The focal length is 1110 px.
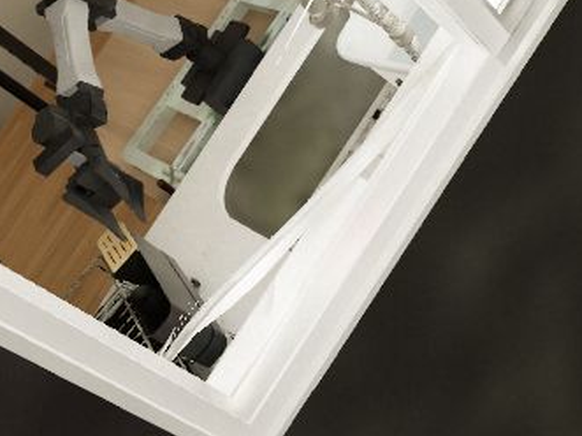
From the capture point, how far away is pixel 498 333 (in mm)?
1642

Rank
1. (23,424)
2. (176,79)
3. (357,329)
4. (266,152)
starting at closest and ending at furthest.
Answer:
(23,424) < (357,329) < (266,152) < (176,79)

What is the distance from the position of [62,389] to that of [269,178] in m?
1.010

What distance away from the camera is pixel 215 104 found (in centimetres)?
235.5

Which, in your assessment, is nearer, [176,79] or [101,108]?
[101,108]

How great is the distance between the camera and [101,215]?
1786mm

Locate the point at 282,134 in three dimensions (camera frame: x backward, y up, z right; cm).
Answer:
(-217.3, 16.4, -1.7)

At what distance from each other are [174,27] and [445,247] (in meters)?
0.903

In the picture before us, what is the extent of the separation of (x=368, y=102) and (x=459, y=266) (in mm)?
780

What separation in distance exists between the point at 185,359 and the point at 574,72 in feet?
2.469

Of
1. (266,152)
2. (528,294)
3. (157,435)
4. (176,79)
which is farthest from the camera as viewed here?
(176,79)

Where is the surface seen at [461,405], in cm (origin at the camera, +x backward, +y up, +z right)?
(-164.4, -27.7, 25.2)

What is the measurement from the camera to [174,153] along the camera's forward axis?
2580 mm

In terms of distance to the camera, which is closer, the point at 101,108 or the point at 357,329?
the point at 357,329

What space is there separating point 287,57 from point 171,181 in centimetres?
45.9

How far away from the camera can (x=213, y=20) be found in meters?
2.767

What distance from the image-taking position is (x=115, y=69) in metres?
2.974

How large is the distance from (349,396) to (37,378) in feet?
1.529

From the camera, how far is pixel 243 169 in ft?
7.038

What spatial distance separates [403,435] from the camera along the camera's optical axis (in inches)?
62.63

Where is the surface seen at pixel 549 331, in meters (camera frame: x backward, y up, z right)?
(-1.709, -0.174, 0.395)

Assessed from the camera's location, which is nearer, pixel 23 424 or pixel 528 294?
pixel 23 424

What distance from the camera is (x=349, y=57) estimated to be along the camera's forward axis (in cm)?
210.0
